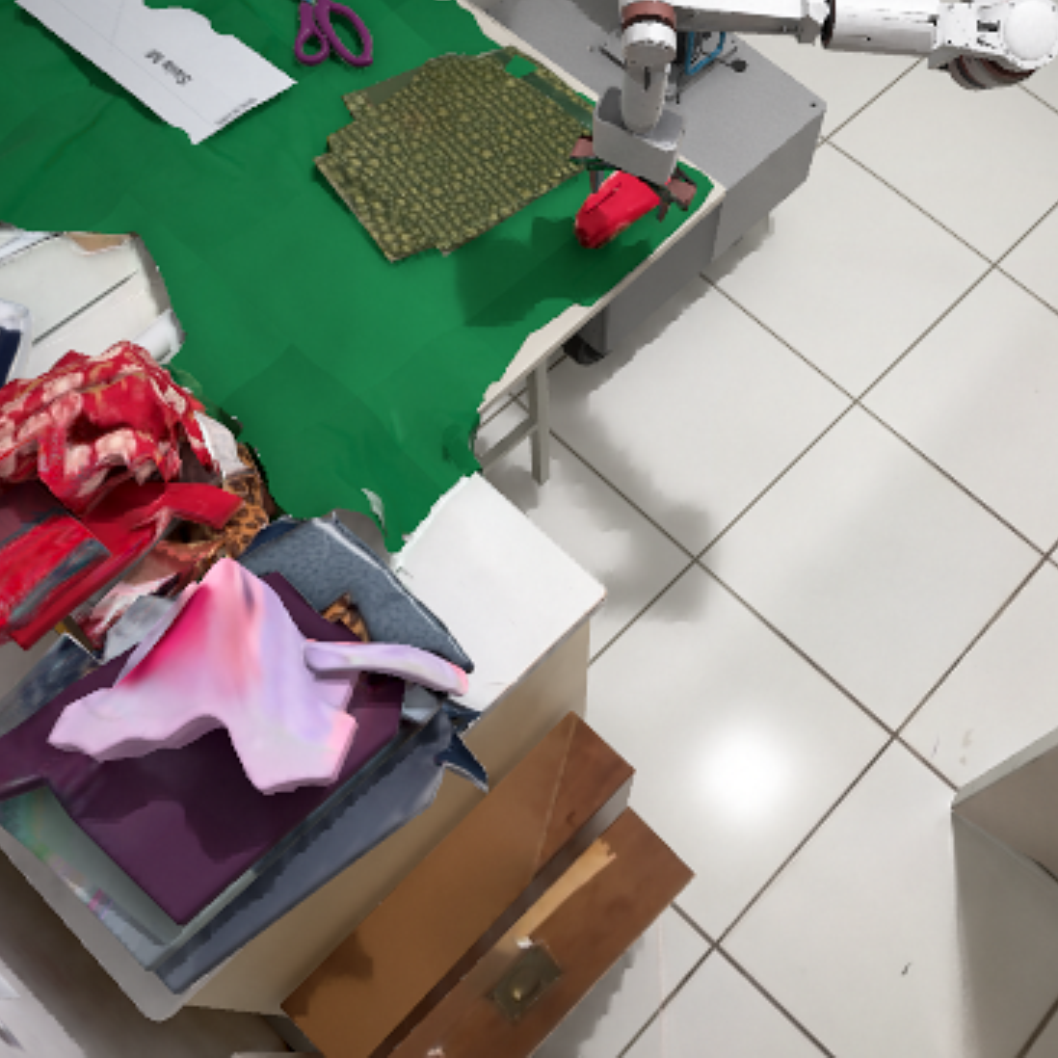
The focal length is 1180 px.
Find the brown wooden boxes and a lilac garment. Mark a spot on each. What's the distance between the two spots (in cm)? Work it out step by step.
Brown wooden boxes: pixel (518, 972), depth ≈ 136.1 cm
Lilac garment: pixel (221, 674), depth ≈ 87.5 cm
Gap in the image plane ≈ 43.8 cm
Depth gap = 136.1 - 87.5 = 48.6 cm
Straight-line distance = √(gap in the image plane² + depth gap²) = √(43.8² + 48.6²) = 65.4 cm
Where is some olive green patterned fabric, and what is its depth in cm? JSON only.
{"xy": [426, 169], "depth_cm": 136.8}
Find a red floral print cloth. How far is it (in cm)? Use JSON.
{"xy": [13, 443], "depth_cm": 96.7}
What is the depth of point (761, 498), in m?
2.18
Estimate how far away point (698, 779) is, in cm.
195.6
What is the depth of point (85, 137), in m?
1.33
